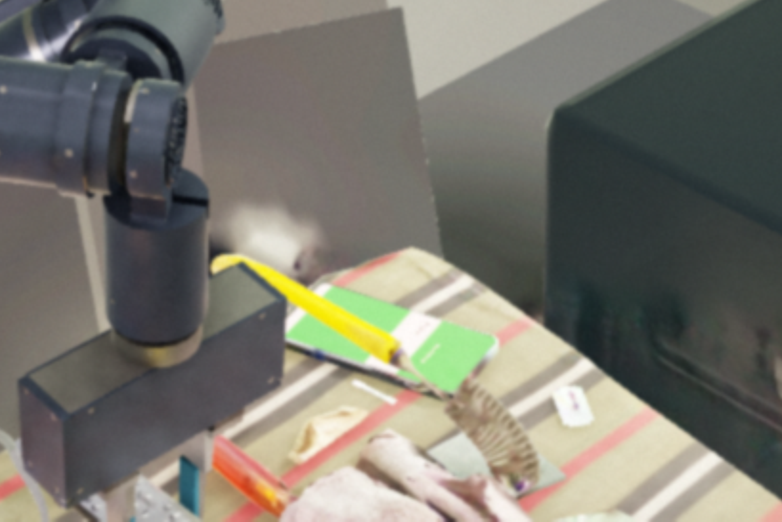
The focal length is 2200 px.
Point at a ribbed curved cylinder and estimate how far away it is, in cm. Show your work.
Position in the image: (488, 436)
Endpoints: (443, 408), (529, 493)
Size in pixels = √((529 − 443)² + (493 − 408)²) = 121 px
Physical size ≈ 8.1 cm
Depth = focal length × physical size / size in pixels = 2200 × 8.1 / 121 = 147.3 cm
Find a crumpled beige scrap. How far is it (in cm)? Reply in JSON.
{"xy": [312, 429], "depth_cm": 154.0}
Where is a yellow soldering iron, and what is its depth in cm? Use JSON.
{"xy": [348, 326], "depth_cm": 148.5}
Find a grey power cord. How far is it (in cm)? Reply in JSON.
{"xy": [4, 438], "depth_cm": 139.2}
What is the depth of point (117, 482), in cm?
127.4
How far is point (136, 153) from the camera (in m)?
1.139
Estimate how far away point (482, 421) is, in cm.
146.5
